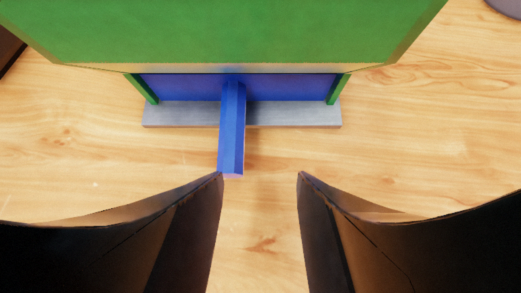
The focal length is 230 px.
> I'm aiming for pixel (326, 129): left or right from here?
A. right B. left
A
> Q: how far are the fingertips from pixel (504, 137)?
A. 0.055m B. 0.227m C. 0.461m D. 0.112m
B
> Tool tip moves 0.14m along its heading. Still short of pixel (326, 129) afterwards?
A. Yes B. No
B
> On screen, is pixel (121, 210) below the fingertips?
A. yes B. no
A
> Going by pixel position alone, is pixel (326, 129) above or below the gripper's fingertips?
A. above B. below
A
